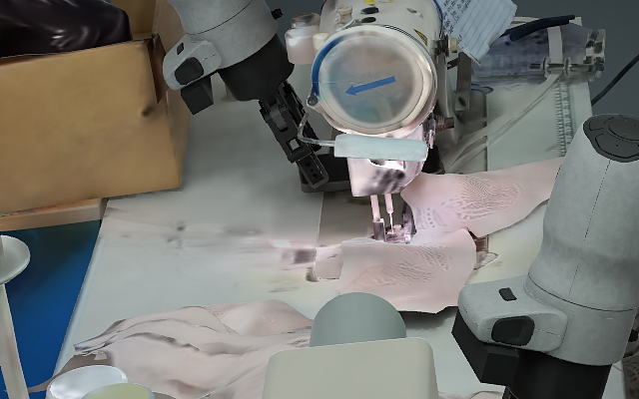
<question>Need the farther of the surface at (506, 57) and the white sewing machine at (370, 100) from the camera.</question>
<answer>The surface at (506, 57)</answer>
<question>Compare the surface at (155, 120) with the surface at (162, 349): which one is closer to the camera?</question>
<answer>The surface at (162, 349)</answer>
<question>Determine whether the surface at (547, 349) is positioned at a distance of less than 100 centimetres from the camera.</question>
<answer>No</answer>
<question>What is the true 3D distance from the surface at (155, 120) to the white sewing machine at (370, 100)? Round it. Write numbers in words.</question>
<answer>Thirty-seven centimetres</answer>
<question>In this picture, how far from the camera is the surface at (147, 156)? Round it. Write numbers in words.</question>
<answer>Two hundred seventy-seven centimetres</answer>
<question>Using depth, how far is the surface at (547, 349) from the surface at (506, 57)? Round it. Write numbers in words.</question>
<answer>One hundred twelve centimetres</answer>
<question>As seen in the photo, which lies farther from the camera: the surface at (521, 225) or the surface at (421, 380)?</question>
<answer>The surface at (521, 225)</answer>
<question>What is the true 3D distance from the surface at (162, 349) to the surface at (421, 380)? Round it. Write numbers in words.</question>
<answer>Forty-four centimetres</answer>
